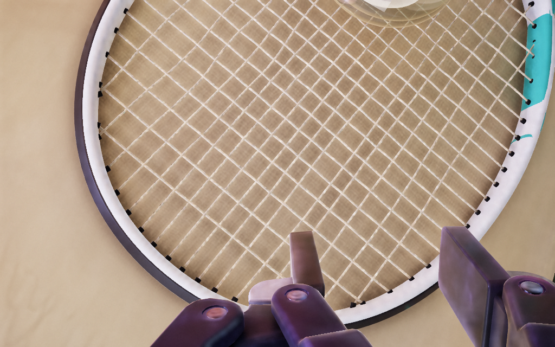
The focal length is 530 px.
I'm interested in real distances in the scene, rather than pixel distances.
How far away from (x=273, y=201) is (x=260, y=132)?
0.044m

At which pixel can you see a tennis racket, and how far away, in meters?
[539, 35], 0.373 meters

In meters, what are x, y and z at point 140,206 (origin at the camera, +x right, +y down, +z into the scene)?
(-0.079, 0.019, 0.306)

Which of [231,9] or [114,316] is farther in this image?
[231,9]

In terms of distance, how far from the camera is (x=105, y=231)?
0.299m

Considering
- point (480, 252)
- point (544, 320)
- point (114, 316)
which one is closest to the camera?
point (544, 320)

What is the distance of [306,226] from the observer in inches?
12.83

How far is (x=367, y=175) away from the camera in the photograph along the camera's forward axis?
0.342 m

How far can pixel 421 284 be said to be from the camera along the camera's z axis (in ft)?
1.015

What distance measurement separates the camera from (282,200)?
32.6cm

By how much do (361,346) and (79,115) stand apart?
0.772 ft

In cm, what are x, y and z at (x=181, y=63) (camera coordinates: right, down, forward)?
(-6.0, -6.9, 33.0)

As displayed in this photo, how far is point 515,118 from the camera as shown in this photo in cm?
37.7

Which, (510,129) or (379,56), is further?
(510,129)

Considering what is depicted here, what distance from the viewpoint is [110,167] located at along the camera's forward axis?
30.7 cm

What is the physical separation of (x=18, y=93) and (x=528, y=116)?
324mm

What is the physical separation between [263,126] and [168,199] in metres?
0.071

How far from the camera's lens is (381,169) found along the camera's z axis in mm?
345
